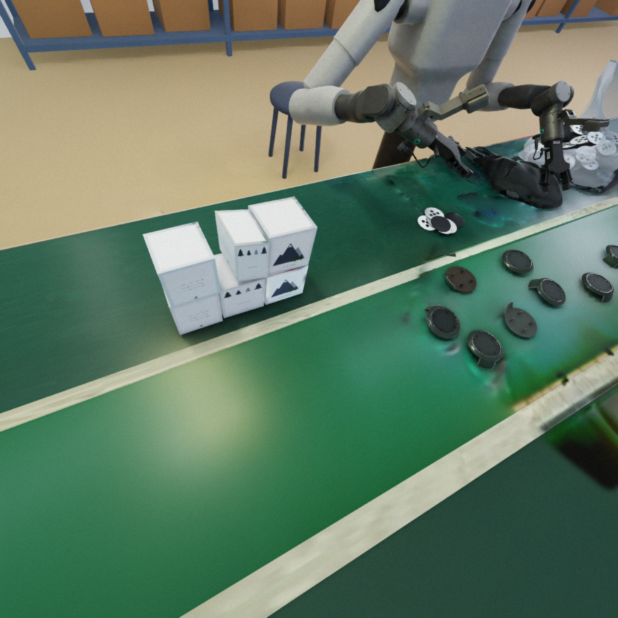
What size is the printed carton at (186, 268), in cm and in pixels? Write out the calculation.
Physical span ≈ 14.2 cm
Endpoints: (171, 227), (198, 299)
Span in pixels = √((198 - 171)² + (299 - 227)²) = 77 px
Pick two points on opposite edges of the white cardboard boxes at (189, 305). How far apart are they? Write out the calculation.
Physical span ≈ 9.6 cm
Endpoints: (171, 312), (218, 296)
Span in pixels = √((218 - 171)² + (312 - 296)²) = 50 px
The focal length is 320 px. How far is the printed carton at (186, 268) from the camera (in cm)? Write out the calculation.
Depth = focal length · physical span / span in pixels = 320 · 14.2 / 77 = 59.0 cm
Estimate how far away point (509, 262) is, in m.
0.94
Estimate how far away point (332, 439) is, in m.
0.64
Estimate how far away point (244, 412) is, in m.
0.65
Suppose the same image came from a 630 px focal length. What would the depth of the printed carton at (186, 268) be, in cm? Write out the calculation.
Depth = focal length · physical span / span in pixels = 630 · 14.2 / 77 = 116.2 cm
